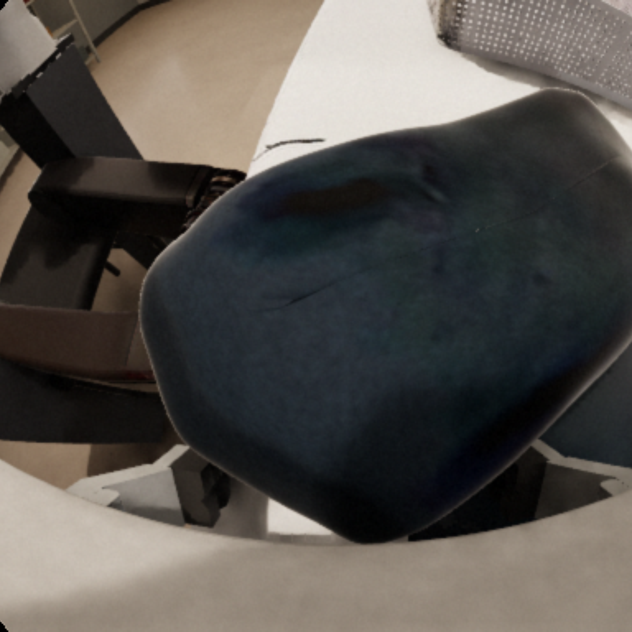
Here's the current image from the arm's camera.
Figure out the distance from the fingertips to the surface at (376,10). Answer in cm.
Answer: 34.6 centimetres
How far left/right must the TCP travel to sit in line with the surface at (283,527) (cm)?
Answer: left 2.6 centimetres
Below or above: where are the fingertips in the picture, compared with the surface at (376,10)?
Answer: below
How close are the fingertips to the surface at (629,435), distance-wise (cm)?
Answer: 11.8 centimetres
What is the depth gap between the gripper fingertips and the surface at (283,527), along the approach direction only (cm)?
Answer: 0.6 centimetres
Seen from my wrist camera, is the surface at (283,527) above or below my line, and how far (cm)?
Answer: down 2.6 centimetres
